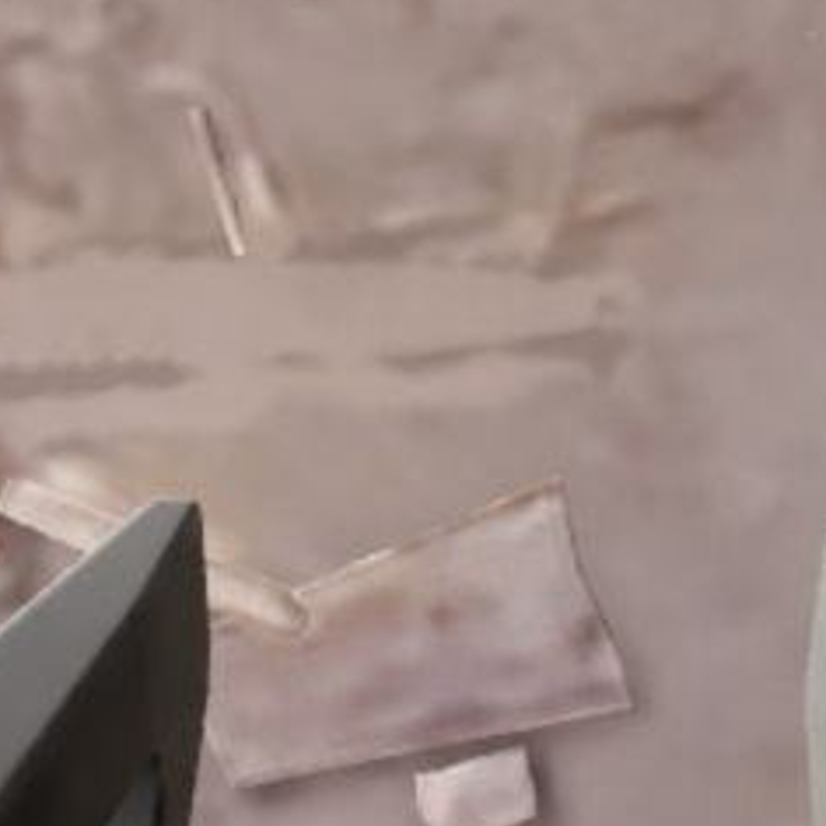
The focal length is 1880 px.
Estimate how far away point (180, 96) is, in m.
0.263
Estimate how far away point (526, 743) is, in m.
0.270
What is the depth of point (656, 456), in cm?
26.7
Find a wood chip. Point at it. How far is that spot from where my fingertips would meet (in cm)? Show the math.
Where the fingertips would meet: at (510, 593), depth ≈ 11.5 cm
Wood chip: at (519, 663), depth ≈ 26.7 cm
Ahead = object depth - fingertip depth = 26.7 - 11.5 = 15.2 cm
Right of the fingertips ≈ 0.1 cm
Down from the fingertips ≈ 4.6 cm
Distance = √(ahead² + right² + down²) = √(15.2² + 0.1² + 4.6²) = 15.9 cm
